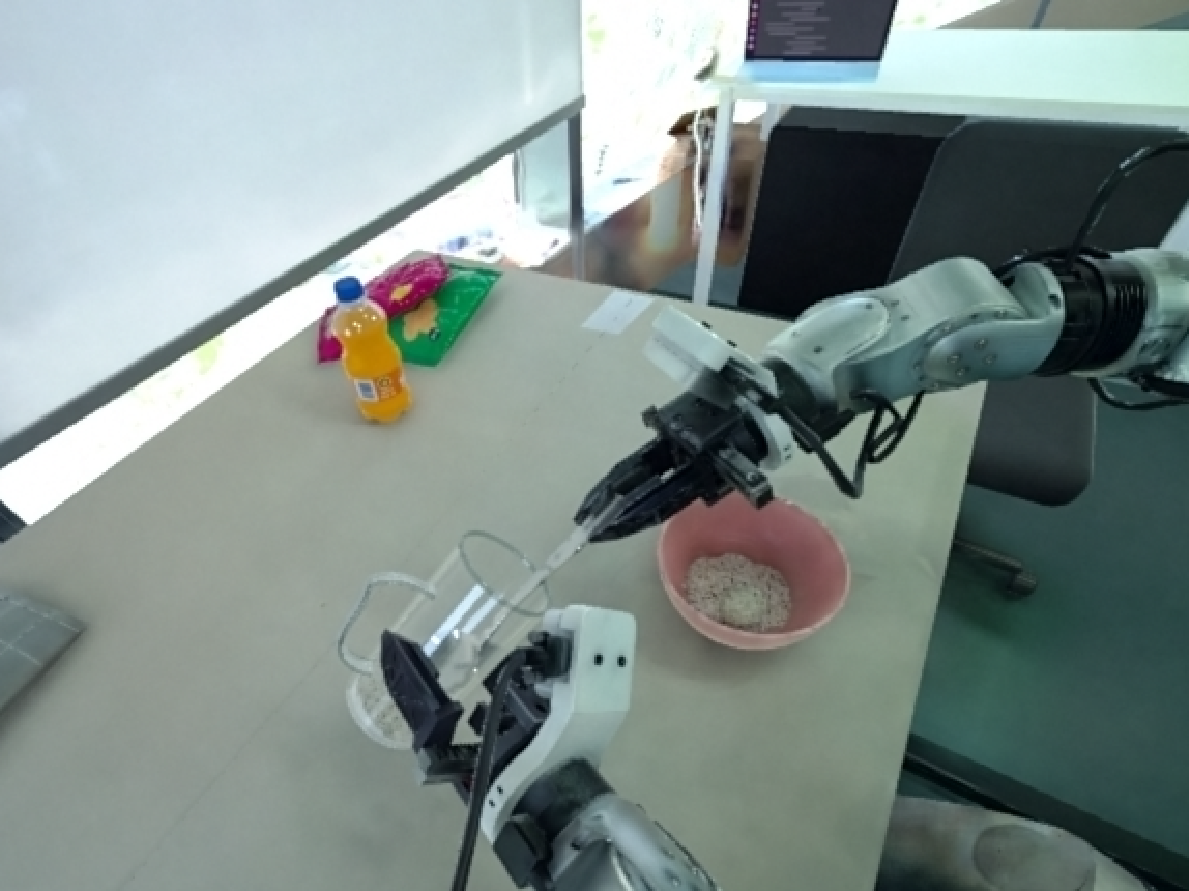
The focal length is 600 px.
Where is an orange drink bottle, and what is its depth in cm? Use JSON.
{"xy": [375, 398], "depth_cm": 65.6}
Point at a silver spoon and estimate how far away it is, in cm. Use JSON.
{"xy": [541, 572], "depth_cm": 35.5}
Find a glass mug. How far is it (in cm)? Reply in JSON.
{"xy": [483, 628], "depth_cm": 31.7}
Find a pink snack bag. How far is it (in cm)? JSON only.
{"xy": [398, 295], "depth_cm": 79.2}
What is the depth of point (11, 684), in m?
0.483
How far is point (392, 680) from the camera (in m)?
0.308
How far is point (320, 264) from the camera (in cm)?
102.7
